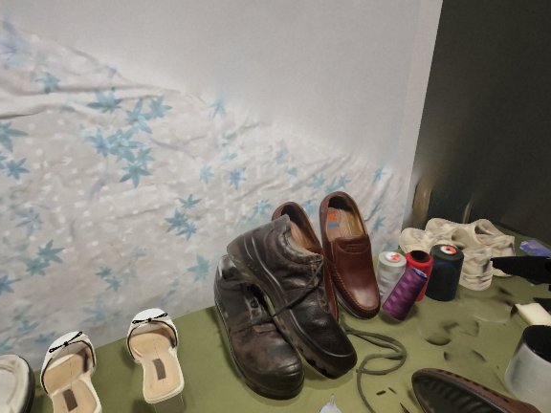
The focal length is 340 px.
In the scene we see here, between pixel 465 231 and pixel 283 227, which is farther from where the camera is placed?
pixel 465 231

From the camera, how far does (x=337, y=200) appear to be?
0.838 meters

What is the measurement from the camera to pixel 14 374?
523 millimetres

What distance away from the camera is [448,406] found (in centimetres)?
50.3

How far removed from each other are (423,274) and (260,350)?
1.142 feet

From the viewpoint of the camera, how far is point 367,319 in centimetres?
70.6

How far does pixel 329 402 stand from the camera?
47.3 centimetres

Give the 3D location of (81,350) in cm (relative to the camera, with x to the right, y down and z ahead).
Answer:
(-37.1, 27.8, 61.9)

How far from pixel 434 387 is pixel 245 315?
0.998ft

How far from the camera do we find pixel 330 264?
738 millimetres

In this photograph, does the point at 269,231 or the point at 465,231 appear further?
the point at 465,231

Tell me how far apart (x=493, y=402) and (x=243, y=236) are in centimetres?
41.9

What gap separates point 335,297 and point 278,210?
0.209 m

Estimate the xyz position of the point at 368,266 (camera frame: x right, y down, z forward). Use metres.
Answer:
(0.195, 0.128, 0.737)

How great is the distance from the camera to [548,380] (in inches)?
20.56

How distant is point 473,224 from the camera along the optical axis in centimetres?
85.6
